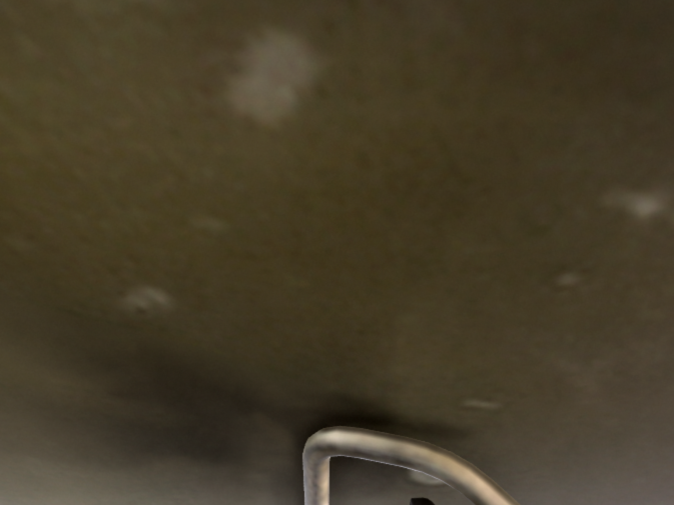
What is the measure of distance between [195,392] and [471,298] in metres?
0.04

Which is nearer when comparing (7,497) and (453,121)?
(453,121)

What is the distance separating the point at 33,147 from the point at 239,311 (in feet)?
0.10

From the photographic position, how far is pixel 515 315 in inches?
3.13

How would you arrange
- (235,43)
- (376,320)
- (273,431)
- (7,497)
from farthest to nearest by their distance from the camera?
(7,497) → (273,431) → (376,320) → (235,43)

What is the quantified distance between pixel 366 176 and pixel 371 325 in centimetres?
2.4

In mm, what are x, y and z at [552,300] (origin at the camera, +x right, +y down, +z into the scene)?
(25, 6, 77)

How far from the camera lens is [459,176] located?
6.5 cm

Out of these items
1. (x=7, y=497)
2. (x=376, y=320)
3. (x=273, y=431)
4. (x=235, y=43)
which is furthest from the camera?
(x=7, y=497)

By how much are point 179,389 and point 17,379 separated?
2.4 centimetres

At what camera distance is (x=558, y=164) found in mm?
63

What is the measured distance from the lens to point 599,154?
62mm

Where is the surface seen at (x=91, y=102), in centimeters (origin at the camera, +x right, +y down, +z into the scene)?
(-2.2, -1.4, 6.1)

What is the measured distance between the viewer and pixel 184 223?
72mm

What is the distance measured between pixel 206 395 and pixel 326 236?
0.126 feet

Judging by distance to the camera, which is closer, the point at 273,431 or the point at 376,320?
the point at 376,320

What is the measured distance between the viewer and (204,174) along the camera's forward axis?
2.63 inches

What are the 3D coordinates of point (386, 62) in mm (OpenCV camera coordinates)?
(4, -16, 56)

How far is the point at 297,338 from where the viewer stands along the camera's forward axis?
86 millimetres

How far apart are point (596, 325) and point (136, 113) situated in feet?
0.19

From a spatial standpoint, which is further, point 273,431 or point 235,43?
point 273,431

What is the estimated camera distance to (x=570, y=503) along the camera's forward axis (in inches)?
4.55

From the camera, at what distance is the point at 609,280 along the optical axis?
74mm
